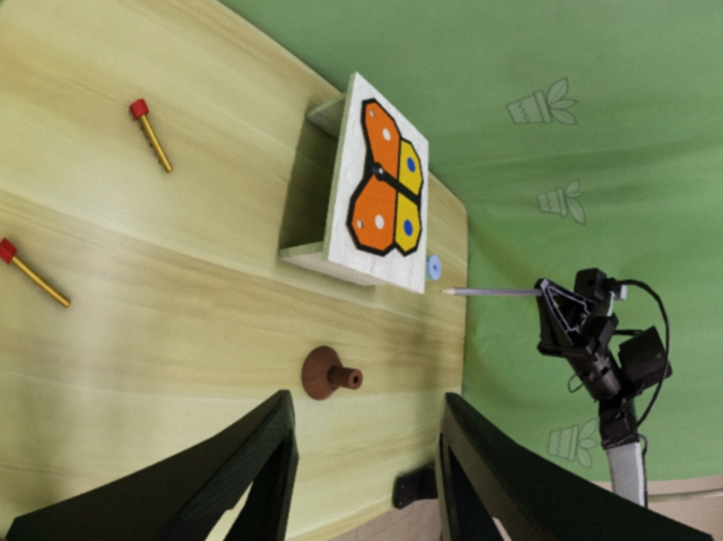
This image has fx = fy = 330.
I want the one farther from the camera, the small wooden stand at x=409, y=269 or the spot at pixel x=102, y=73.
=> The small wooden stand at x=409, y=269.
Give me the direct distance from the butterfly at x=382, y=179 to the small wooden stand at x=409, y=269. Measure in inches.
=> 4.7 inches.
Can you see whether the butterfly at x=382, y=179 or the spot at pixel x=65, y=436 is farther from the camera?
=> The butterfly at x=382, y=179.
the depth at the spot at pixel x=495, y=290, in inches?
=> 12.5 inches.
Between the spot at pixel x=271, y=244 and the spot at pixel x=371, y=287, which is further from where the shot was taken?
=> The spot at pixel x=371, y=287.
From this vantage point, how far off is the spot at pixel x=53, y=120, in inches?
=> 7.2 inches.
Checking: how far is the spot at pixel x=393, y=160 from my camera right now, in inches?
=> 16.0 inches.
